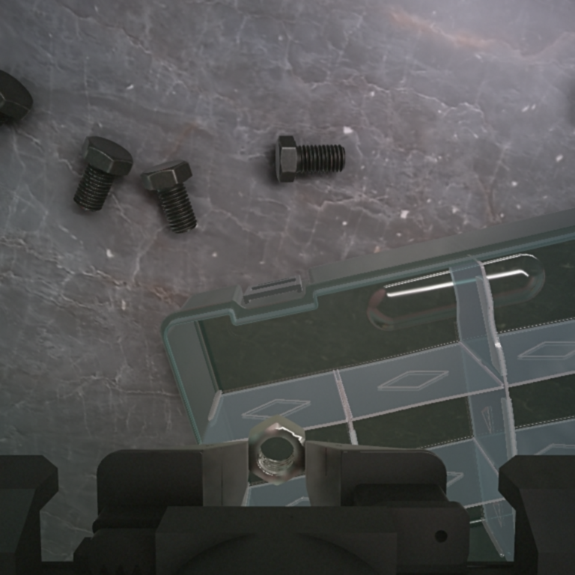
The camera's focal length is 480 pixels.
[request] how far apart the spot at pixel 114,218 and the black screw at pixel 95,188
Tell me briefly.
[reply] Looks like 2.3 centimetres.
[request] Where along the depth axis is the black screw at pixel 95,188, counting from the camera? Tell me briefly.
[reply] Close to 23.6 centimetres.
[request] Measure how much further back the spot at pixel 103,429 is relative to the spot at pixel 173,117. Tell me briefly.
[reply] 4.9 centimetres more distance.
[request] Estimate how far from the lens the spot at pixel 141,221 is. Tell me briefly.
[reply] 25.7 centimetres.
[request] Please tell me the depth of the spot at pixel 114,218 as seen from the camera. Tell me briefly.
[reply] The depth is 25.6 centimetres.
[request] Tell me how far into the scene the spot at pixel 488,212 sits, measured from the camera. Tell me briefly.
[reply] It's roughly 25.9 centimetres from the lens.
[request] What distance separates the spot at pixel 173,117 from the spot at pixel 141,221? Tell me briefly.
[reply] Around 5.6 centimetres, point to point.
